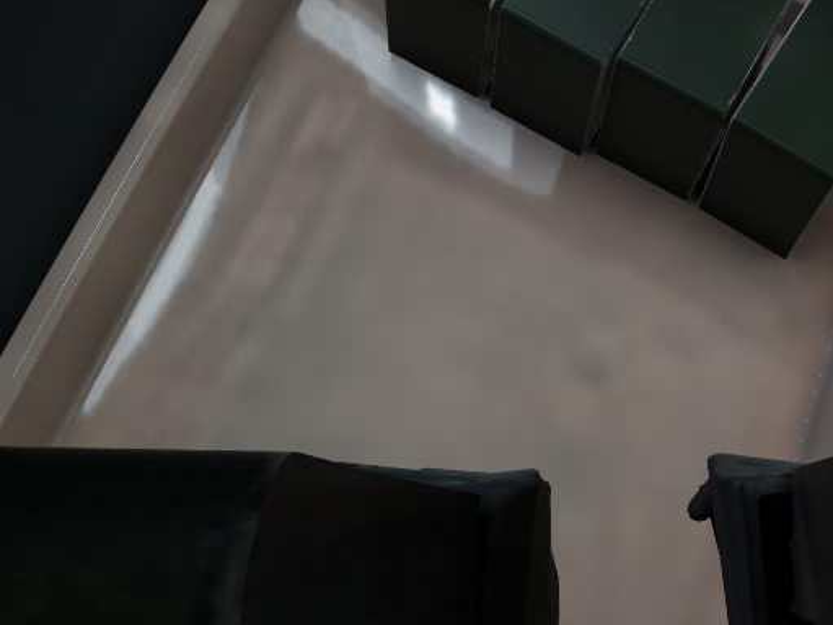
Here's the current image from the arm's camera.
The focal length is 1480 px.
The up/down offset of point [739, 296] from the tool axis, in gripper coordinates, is 1.8 cm down.
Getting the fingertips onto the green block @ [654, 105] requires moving 0.5 cm right, 2.0 cm up and 15.0 cm forward.
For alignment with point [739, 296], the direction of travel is right.
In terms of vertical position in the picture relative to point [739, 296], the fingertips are further down.
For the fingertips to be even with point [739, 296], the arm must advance 16.2 cm.
